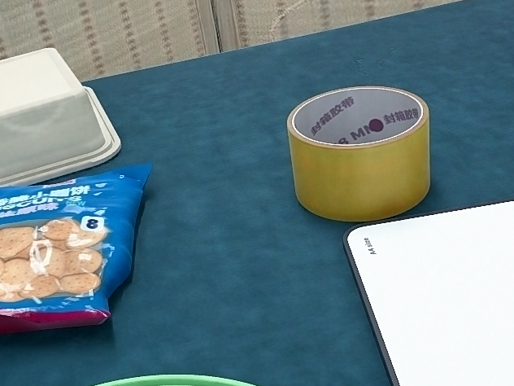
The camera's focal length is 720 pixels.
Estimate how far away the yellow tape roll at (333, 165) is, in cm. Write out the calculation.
Physical size ≈ 8.2 cm
Opposite edges: (291, 155), (429, 152)
Size in the image = √((429 − 291)² + (155 − 152)²) = 138 px
Depth = focal length × physical size / size in the image = 720 × 8.2 / 138 = 42.8 cm
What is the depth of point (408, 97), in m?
0.453
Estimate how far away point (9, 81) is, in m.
0.596
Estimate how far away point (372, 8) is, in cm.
96.4
